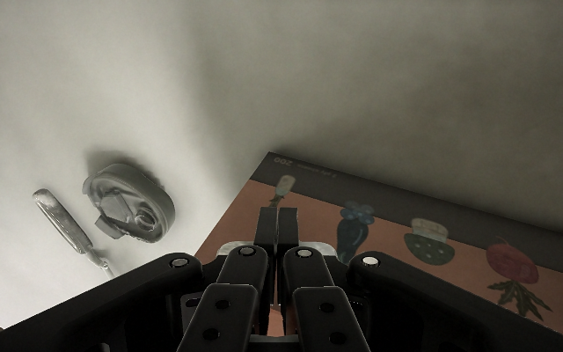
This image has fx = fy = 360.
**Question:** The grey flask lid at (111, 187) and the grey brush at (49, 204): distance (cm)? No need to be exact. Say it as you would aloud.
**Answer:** eleven centimetres

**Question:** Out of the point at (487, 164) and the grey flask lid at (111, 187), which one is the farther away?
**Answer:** the grey flask lid at (111, 187)

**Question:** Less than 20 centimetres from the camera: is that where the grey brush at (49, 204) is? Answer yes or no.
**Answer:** no

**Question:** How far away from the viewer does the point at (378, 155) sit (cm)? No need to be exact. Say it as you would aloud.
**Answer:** twenty-four centimetres

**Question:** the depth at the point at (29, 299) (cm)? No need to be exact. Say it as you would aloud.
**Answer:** sixty-two centimetres

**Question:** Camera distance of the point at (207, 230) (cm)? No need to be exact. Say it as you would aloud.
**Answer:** thirty-five centimetres

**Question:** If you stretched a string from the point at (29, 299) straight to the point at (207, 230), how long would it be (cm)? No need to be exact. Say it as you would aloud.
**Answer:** forty-nine centimetres

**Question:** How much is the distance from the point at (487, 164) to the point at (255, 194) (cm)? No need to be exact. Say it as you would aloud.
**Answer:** fourteen centimetres

